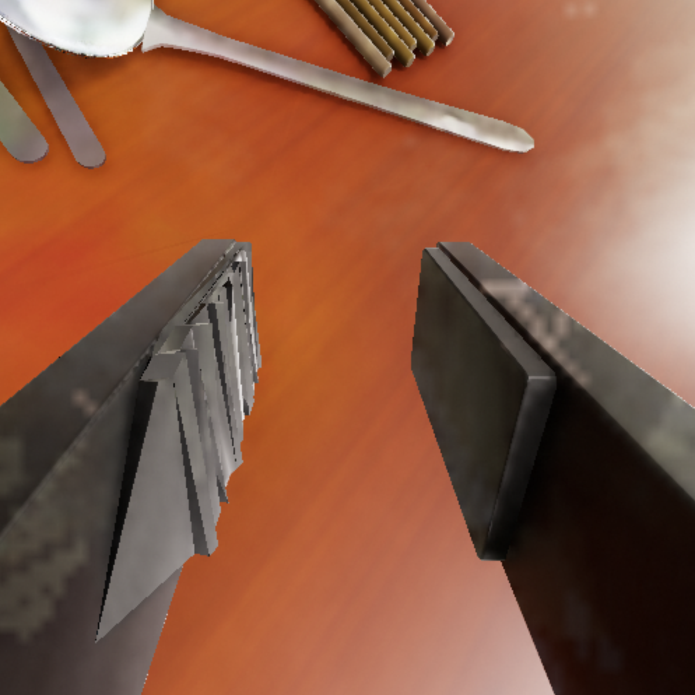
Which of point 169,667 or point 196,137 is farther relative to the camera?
point 196,137

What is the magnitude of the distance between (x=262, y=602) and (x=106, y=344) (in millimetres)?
110

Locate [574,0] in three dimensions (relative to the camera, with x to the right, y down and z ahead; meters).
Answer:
(0.126, -0.193, 0.216)

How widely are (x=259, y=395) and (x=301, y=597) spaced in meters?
0.061

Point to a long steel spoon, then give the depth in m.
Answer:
[90, 148], 0.127 m

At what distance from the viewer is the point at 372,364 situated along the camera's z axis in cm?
14.4

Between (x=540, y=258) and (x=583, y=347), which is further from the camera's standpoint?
(x=540, y=258)

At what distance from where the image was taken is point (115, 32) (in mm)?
136

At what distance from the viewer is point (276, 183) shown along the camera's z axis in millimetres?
146

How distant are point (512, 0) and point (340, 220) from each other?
6.58 inches

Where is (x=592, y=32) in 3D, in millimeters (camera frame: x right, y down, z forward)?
(134, -173, 215)

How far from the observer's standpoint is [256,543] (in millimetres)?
124

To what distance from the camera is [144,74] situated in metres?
0.139

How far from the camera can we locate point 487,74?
0.611 feet

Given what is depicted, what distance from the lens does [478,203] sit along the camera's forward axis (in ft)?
0.559

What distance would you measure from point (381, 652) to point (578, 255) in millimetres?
170

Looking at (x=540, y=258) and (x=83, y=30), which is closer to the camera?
(x=83, y=30)

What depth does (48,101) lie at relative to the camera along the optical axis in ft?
0.412
